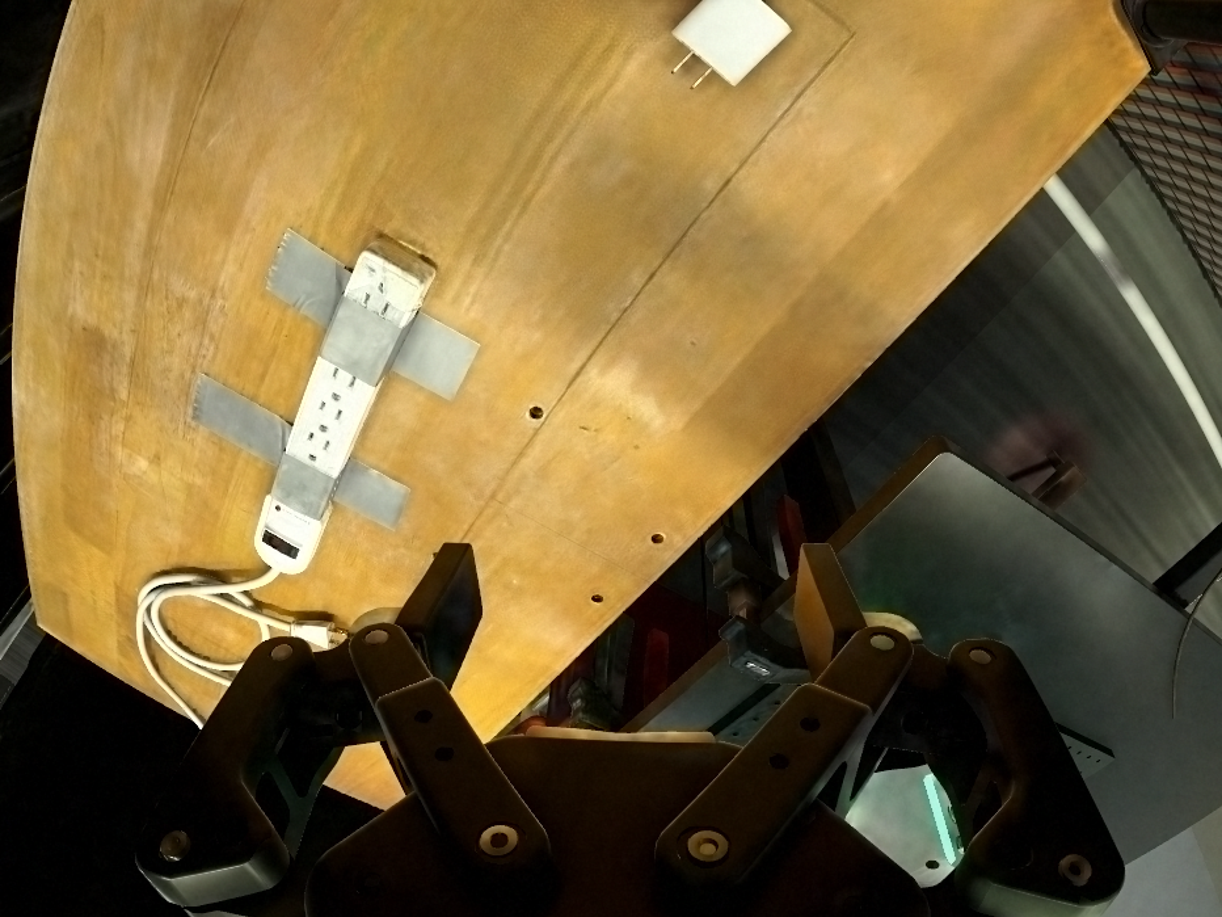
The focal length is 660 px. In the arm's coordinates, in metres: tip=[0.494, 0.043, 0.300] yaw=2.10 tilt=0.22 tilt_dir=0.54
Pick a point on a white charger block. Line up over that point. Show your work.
White charger block: at (723, 24)
Where the gripper would land: (655, 269)
Gap right in the picture ≈ 0.033 m
Gap up in the picture ≈ 0.138 m
Picture right, in the arm's axes = (cos(yaw), sin(yaw)) = (cos(2.10), sin(2.10)) = (-0.505, 0.863)
Picture up, in the arm's axes = (-sin(yaw), cos(yaw)) = (-0.863, -0.505)
Move = gap right × picture right + gap up × picture up = 0.033 × (-0.505, 0.863) + 0.138 × (-0.863, -0.505) = (-0.136, -0.041) m
Target = tip + move = (0.494, 0.043) + (-0.136, -0.041) = (0.358, 0.002) m
Distance to move = √((-0.136)² + (-0.041)²) = 0.142 m
Already lined up (within 0.02 m)? 0.142 ≥ 0.02, so no
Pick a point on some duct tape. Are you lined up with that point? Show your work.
Duct tape: at (295, 264)
Where the gripper would land: (655, 269)
Gap right in the picture ≈ -0.225 m
Gap up in the picture ≈ 0.021 m
Picture right, in the arm's axes = (cos(yaw), sin(yaw)) = (cos(2.10), sin(2.10)) = (-0.505, 0.863)
Picture up, in the arm's axes = (-sin(yaw), cos(yaw)) = (-0.863, -0.505)
Move = gap right × picture right + gap up × picture up = -0.225 × (-0.505, 0.863) + 0.021 × (-0.863, -0.505) = (0.096, -0.205) m
Target = tip + move = (0.494, 0.043) + (0.096, -0.205) = (0.590, -0.162) m
Distance to move = √(0.096² + (-0.205)²) = 0.226 m
Lined up (within 0.02 m)? 0.226 ≥ 0.02, so no
